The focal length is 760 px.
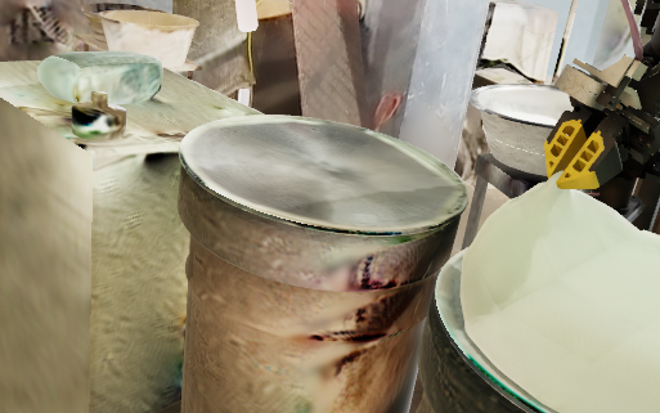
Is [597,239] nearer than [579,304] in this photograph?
No

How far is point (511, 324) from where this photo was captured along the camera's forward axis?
68.1cm

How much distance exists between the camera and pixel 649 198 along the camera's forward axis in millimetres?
1588

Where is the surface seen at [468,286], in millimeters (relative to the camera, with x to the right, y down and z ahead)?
(126, 73, 692)

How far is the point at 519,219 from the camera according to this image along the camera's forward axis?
2.489 ft

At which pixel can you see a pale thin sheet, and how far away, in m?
(614, 345), 0.676 m

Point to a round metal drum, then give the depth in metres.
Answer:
(359, 170), 1.042 metres

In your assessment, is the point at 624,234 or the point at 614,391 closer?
the point at 614,391

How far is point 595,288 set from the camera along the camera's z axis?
75.5 cm

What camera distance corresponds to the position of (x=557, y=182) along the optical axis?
770 mm

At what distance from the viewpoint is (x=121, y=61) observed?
1317mm

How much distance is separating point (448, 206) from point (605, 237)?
0.207 meters

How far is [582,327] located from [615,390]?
9.2 centimetres

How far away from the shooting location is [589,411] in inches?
22.71

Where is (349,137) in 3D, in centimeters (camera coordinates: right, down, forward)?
(2.9, -10.5, 115.4)

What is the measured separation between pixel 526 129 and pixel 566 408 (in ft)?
5.000

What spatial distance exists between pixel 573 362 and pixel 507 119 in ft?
4.712

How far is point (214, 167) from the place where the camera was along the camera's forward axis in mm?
949

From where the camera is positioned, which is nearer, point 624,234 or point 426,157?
point 624,234

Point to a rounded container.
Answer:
(61, 70)

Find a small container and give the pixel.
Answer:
[88,116]
